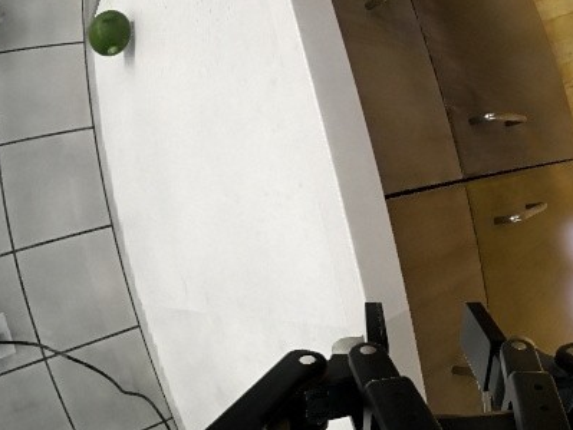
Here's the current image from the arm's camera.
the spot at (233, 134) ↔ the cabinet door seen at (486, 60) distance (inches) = 14.0
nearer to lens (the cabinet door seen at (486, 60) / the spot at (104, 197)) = cabinet door seen at (486, 60)
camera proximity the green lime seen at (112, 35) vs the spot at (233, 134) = spot at (233, 134)
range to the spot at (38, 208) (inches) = 25.9
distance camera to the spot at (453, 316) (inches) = 12.7
